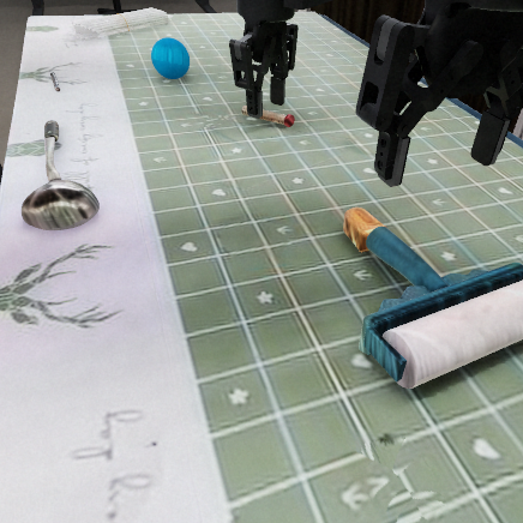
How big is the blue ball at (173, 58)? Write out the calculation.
Real span ~ 6.2 cm
Edge pixels: (151, 58), (189, 58)
Span in pixels = 189 - 151 = 38 px
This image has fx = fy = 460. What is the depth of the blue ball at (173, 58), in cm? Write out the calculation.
Depth = focal length * real span / span in pixels = 460 * 6.2 / 38 = 75.1 cm
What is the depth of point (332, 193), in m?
0.548
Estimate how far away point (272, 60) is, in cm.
65.3
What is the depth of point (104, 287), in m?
0.406
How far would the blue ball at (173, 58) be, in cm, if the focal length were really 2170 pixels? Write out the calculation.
Depth = focal length * real span / span in pixels = 2170 * 6.2 / 38 = 354.1 cm
